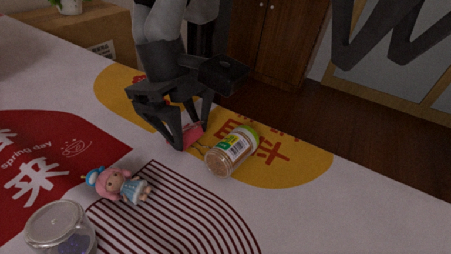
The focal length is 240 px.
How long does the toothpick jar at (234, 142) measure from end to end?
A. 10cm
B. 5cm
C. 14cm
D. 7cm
D. 7cm

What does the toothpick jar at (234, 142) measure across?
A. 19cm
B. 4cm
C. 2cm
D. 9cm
B. 4cm

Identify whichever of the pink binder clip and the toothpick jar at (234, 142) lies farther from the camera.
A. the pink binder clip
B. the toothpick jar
A. the pink binder clip

